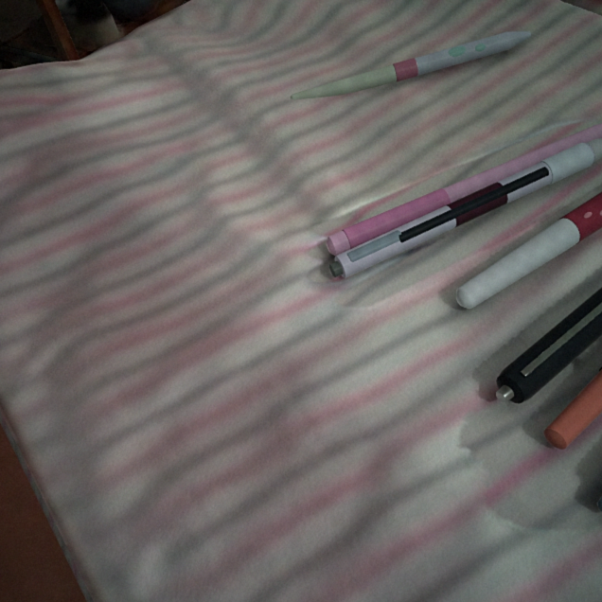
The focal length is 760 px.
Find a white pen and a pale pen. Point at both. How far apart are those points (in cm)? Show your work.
White pen: at (597, 213), depth ≈ 28.7 cm
Pale pen: at (365, 81), depth ≈ 40.8 cm
Difference in the image plane ≈ 11.9 cm
Depth difference = 40.8 − 28.7 = 12.1 cm
Straight-line distance = √(difference in the image plane² + depth difference²) = √(11.9² + 12.1²) = 17.0 cm
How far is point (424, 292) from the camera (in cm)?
29.6
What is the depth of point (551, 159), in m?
0.317
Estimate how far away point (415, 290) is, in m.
0.298
